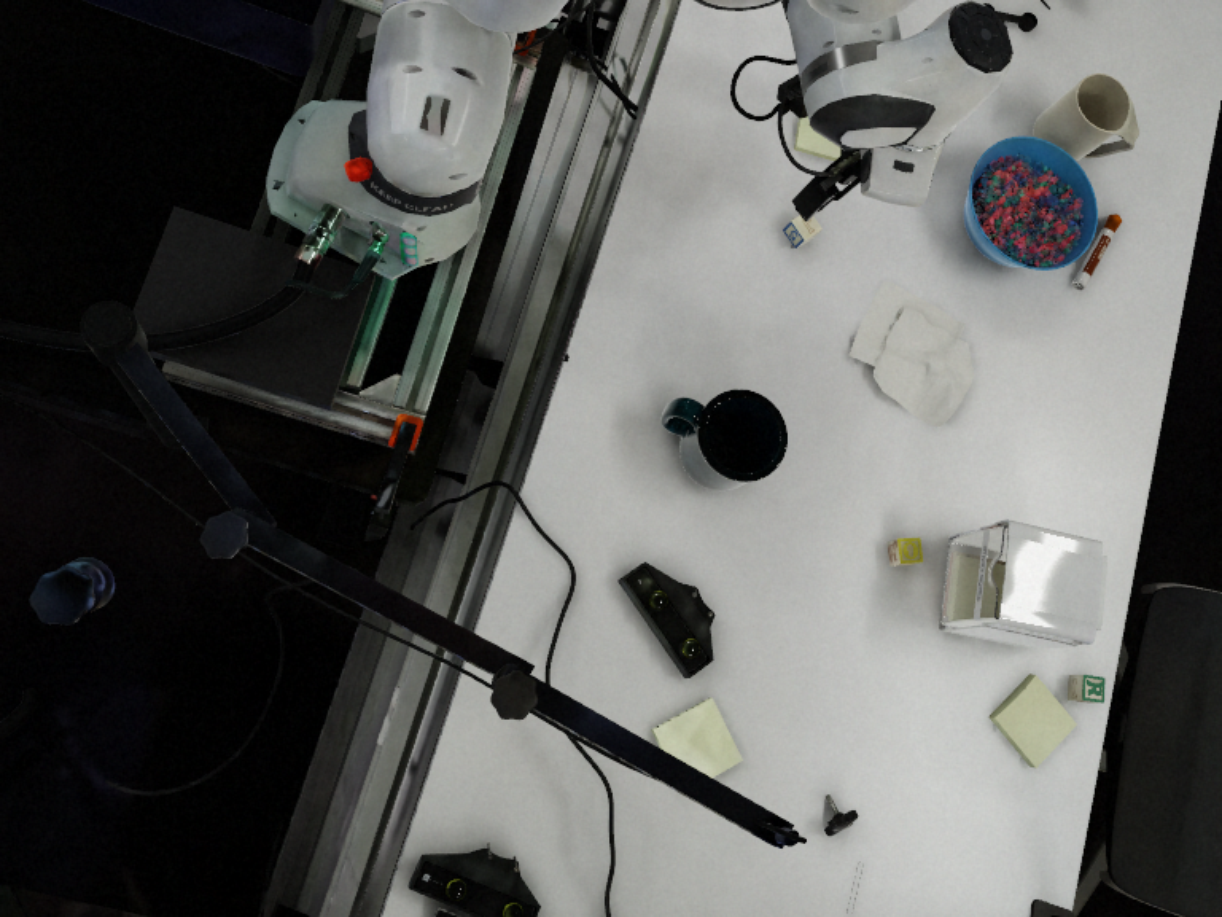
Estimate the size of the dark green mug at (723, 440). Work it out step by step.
Actual span ~ 12.6 cm
Opposite edges: (679, 447), (787, 431)
Span in the image = sqrt((787 - 679)**2 + (447 - 431)**2) = 109 px
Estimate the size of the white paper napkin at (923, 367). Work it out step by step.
Actual span ~ 11.4 cm
Opposite edges: (886, 344), (965, 394)
Span in the image = sqrt((965 - 886)**2 + (394 - 344)**2) = 93 px
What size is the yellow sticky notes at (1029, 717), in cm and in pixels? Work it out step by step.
Actual span ~ 8.2 cm
Opposite edges: (1010, 693), (1055, 748)
Span in the image = sqrt((1055 - 1010)**2 + (748 - 693)**2) = 71 px
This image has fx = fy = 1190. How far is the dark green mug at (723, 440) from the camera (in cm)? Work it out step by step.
Distance from the camera = focal length * actual span / span in the image = 1190 * 12.6 / 109 = 137.6 cm
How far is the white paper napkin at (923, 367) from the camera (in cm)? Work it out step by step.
Distance from the camera = focal length * actual span / span in the image = 1190 * 11.4 / 93 = 145.9 cm
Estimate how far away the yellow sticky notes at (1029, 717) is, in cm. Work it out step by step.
Distance from the camera = focal length * actual span / span in the image = 1190 * 8.2 / 71 = 137.4 cm
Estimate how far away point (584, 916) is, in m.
1.250
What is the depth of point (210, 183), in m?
1.298
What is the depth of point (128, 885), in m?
1.856
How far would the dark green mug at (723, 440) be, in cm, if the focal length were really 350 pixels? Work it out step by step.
Distance from the camera = focal length * actual span / span in the image = 350 * 12.6 / 109 = 40.5 cm
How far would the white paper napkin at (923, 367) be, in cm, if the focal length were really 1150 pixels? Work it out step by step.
Distance from the camera = focal length * actual span / span in the image = 1150 * 11.4 / 93 = 141.0 cm
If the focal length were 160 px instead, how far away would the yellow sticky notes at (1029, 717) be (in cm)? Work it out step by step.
Distance from the camera = focal length * actual span / span in the image = 160 * 8.2 / 71 = 18.5 cm
